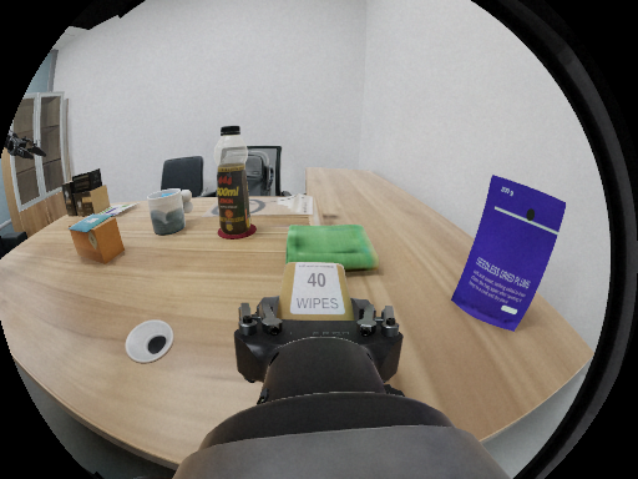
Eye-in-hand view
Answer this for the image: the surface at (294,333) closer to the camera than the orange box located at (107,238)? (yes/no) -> yes
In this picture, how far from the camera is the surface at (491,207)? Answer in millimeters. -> 247 mm
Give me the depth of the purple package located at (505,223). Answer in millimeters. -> 235 mm
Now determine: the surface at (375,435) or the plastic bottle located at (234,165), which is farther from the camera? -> the plastic bottle located at (234,165)
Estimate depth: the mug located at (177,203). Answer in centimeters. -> 45.6 cm
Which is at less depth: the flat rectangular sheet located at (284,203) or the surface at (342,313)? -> the surface at (342,313)
